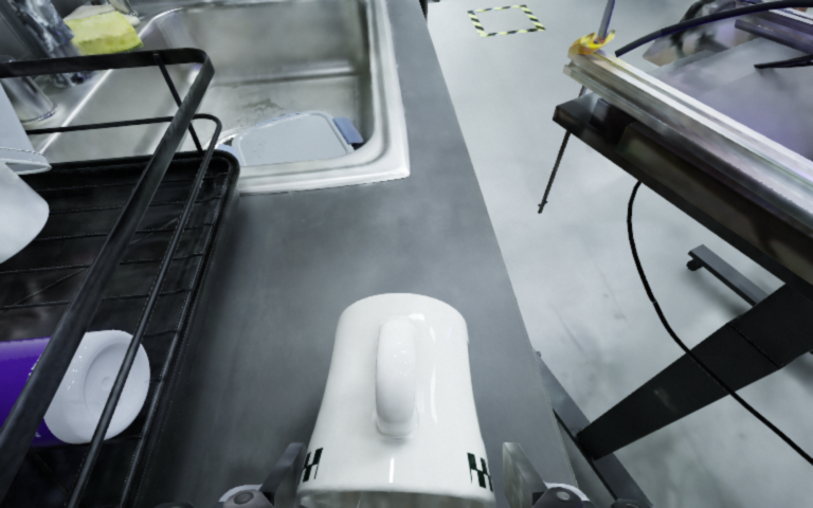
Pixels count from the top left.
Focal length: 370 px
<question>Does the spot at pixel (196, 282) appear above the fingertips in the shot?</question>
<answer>yes</answer>
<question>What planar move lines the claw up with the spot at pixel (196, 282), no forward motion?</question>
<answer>left 12.8 cm, up 7.7 cm</answer>
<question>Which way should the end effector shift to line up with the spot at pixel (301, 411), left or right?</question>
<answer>left</answer>
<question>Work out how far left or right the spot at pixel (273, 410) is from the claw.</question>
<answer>left 8.0 cm</answer>
